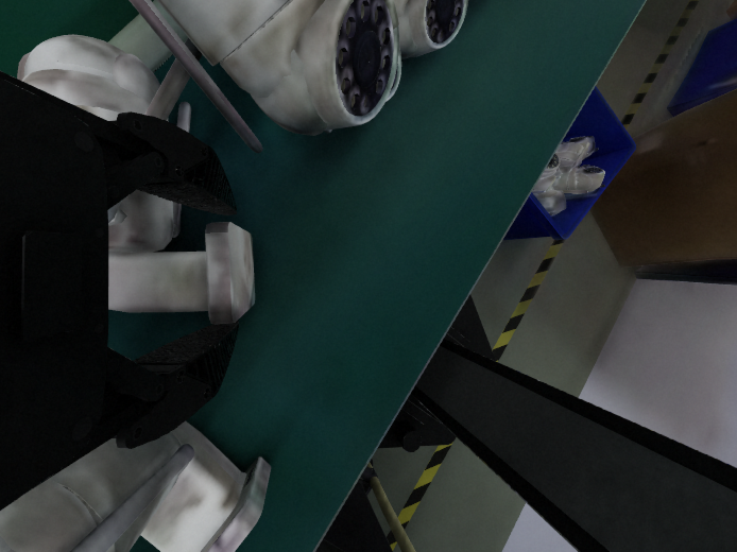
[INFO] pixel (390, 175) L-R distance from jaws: Right by 4.6 inches.
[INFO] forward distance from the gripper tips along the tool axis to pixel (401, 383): 3.8 inches.
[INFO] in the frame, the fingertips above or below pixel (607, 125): Below.
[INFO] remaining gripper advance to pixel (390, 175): 3.9 inches.
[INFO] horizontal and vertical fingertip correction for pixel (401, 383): Right by 5.0 inches, down by 4.7 inches.
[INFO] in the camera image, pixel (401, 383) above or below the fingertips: Below.
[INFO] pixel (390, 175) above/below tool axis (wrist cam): Up by 3.6 inches.
